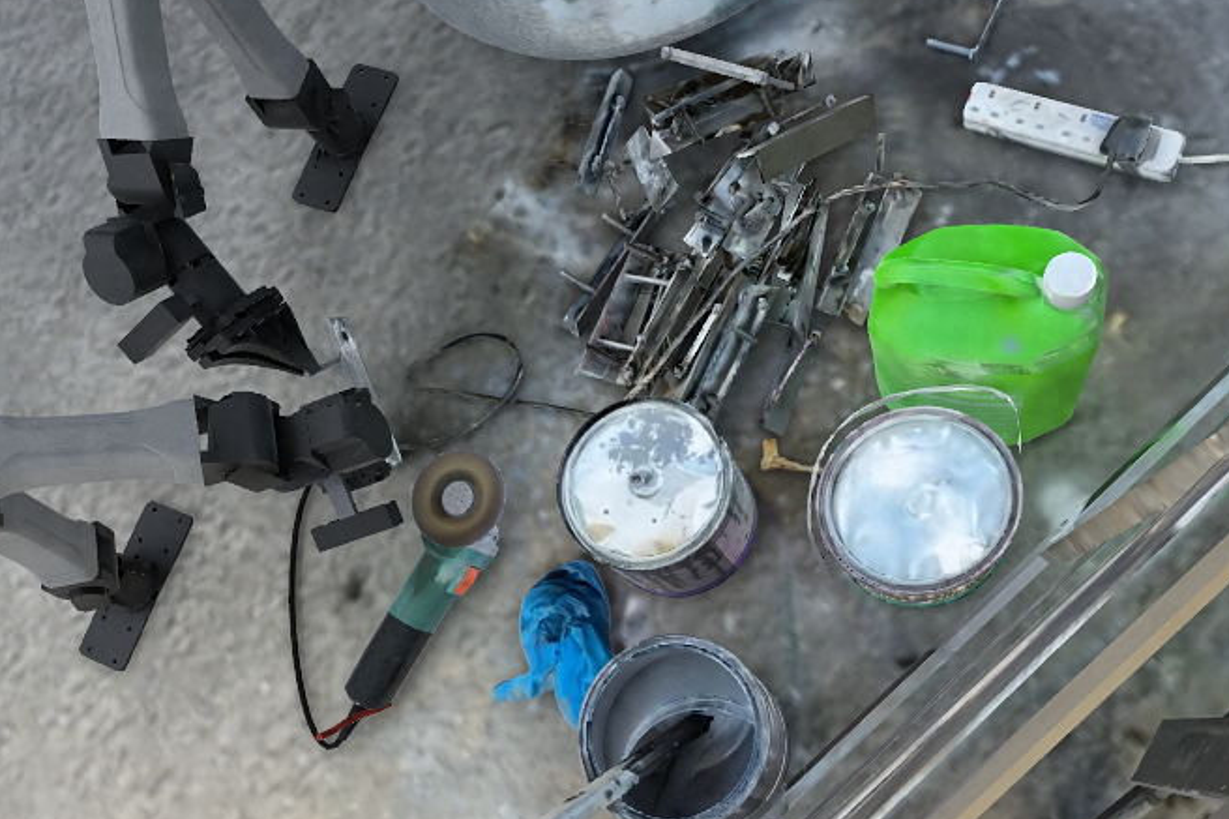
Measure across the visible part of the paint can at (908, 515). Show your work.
Real span ≈ 17.6 cm
Opposite edges: (849, 575), (993, 431)
Apparent span = √((993 - 849)² + (575 - 431)²) = 204 px
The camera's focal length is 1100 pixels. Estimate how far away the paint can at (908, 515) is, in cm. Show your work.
Depth = focal length × real span / apparent span = 1100 × 17.6 / 204 = 94.9 cm
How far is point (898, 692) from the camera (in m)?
1.007
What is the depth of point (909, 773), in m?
0.512
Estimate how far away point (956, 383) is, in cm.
94.8
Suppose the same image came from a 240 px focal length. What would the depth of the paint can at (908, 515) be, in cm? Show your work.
Depth = focal length × real span / apparent span = 240 × 17.6 / 204 = 20.7 cm
